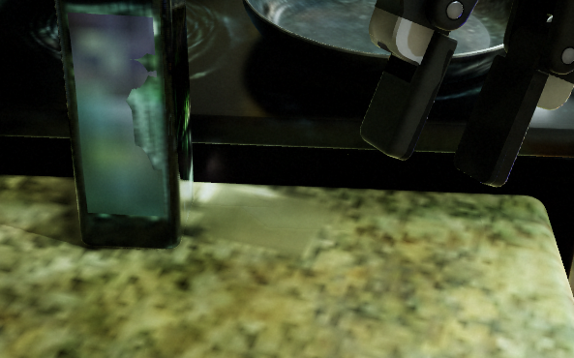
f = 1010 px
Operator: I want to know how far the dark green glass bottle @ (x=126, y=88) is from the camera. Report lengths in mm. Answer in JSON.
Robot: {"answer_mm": 676}
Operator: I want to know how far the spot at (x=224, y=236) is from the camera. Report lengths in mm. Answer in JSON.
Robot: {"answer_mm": 766}
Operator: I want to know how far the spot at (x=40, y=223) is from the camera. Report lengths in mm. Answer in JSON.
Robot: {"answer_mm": 776}
